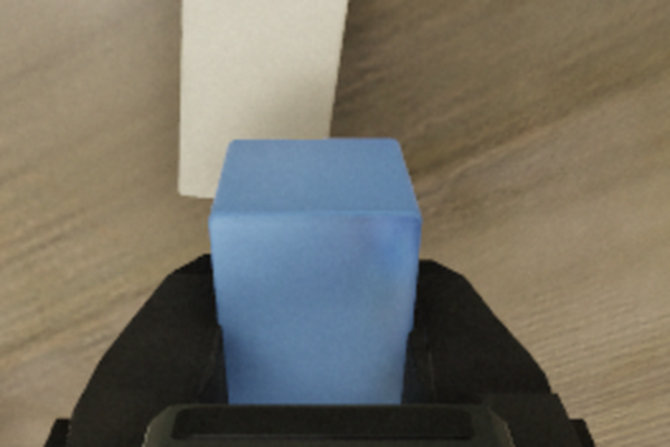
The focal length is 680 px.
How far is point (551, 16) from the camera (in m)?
0.151
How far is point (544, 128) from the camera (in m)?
0.165
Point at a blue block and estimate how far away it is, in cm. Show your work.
Location: (328, 267)
Edge pixels: (213, 271), (418, 271)
Size in the image = 418 − 213 = 205 px
Real size ≈ 2.8 cm
Distance = focal length × real size ÷ size in the image = 680 × 2.8 ÷ 205 = 9.3 cm
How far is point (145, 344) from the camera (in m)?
0.094
